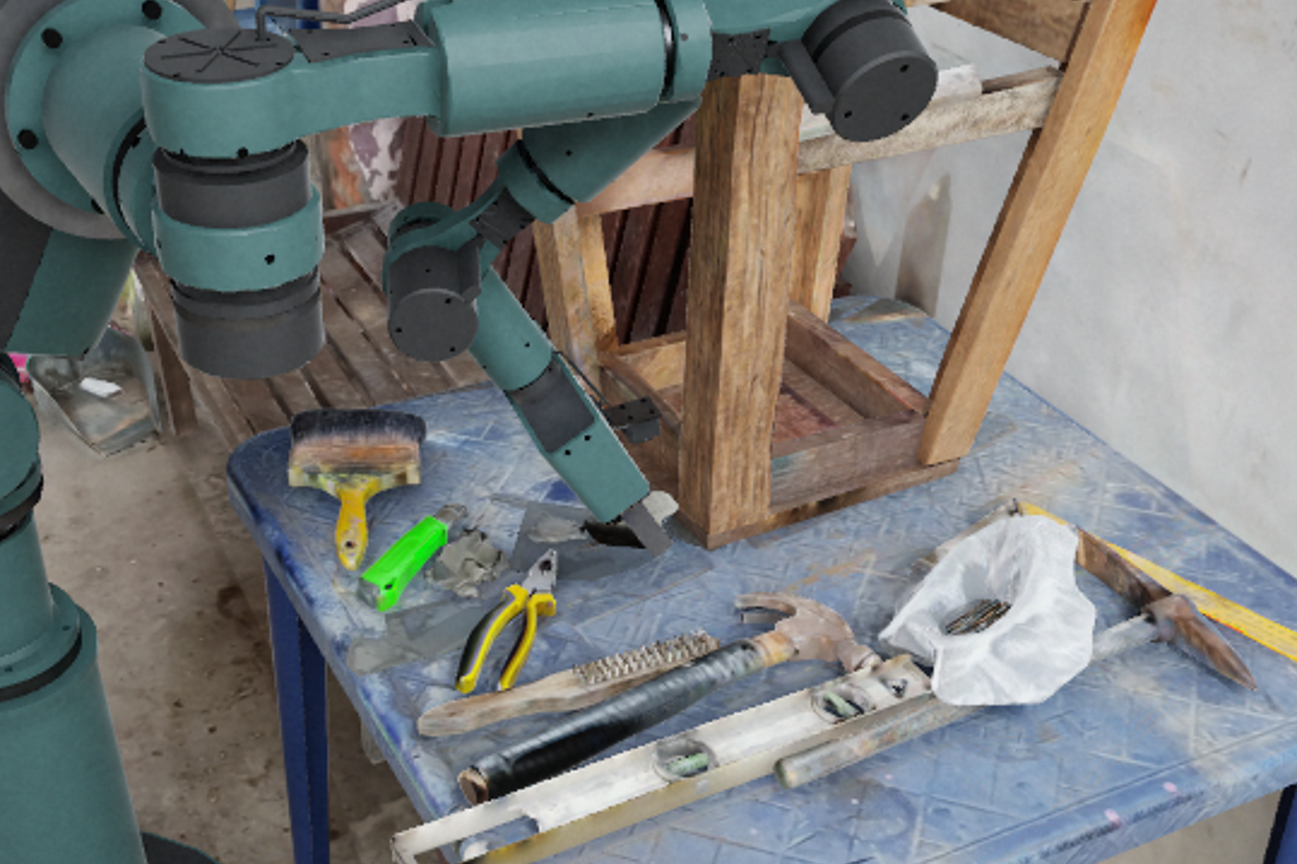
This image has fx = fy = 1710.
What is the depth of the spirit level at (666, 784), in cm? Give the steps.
Real size: about 5.3 cm
Opposite edges: (652, 741), (675, 808)
Size in the image = sqrt((675 - 652)^2 + (808 - 741)^2) = 71 px
Depth = focal length * real size / size in the image = 1710 * 5.3 / 71 = 127.6 cm
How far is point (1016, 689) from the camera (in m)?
1.268
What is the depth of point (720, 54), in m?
0.867
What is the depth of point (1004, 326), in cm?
147.1
